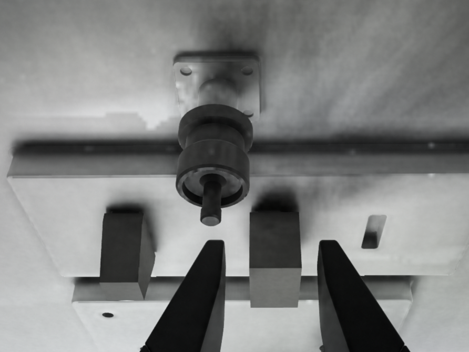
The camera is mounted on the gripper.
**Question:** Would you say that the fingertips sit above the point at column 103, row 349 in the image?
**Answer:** yes

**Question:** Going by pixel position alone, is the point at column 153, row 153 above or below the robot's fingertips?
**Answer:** above

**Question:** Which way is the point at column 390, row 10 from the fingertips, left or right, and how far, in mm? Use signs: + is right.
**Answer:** +22

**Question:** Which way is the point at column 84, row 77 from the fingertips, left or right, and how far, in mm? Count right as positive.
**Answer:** -40

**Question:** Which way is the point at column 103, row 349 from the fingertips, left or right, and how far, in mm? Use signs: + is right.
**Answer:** -61

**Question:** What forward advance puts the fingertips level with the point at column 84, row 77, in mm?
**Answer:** 11

